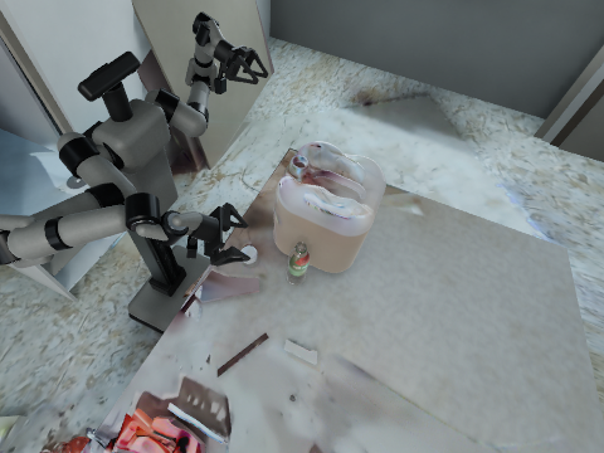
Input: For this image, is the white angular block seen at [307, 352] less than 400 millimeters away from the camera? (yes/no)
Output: no
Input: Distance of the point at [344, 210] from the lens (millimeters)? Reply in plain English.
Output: About 867 millimeters.
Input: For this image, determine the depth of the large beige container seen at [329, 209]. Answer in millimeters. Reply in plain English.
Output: That's 871 millimeters.
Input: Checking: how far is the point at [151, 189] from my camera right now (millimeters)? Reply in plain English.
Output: 1068 millimeters, roughly.
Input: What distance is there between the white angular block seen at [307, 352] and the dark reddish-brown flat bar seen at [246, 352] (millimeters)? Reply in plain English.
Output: About 167 millimeters, straight-line.
